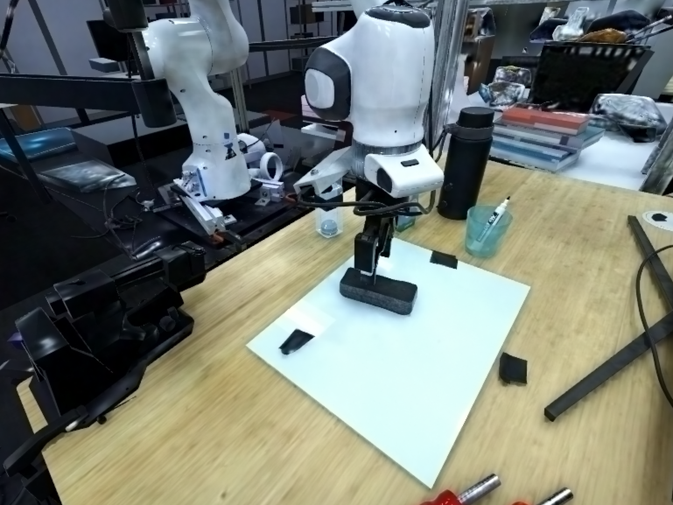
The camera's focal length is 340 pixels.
Question: Please tell me whether the black bottle at (459, 170) or pixel (281, 340) is farther from the camera.
Answer: the black bottle at (459, 170)

Question: Tell which is farther away: the white board at (438, 383) or the black block at (381, 293).
Answer: The more distant is the black block.

Question: How far into the scene is the book at (522, 146), counting from the camera?
Answer: Maybe 1172mm.

Question: I want the one farther from the camera, pixel (423, 367) or the teal cup at (477, 231).
Answer: The teal cup at (477, 231) lies farther out.

Question: Work out how far pixel (366, 129) is from the camera's viewpoint.
Answer: About 402mm from the camera.

